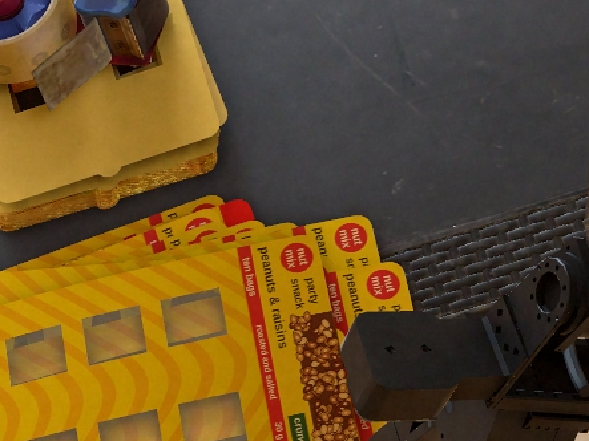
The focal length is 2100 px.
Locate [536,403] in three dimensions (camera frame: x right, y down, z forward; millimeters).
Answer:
(122, 93, 1061)

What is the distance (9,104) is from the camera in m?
1.486

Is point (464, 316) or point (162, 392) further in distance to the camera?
point (162, 392)

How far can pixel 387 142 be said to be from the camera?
1.454 m

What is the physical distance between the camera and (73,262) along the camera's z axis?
4.743 feet

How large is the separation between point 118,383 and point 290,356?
0.114m

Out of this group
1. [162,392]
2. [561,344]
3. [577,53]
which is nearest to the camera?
[561,344]

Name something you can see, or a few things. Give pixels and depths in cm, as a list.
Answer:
- yellow cardboard sheet (185, 152): 145.2 cm

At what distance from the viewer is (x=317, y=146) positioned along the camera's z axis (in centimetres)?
146.3

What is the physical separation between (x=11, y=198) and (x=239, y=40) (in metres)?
0.204

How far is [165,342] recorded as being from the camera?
4.536ft

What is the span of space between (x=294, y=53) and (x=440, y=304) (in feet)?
0.744

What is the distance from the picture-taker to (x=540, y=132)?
1.436 m

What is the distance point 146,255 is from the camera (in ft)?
4.707

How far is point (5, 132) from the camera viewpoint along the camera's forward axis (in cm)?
147.5

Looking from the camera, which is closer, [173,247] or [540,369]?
[540,369]

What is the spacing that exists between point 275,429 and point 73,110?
284 millimetres

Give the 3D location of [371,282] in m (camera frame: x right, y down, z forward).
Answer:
(0.051, 0.041, 1.399)
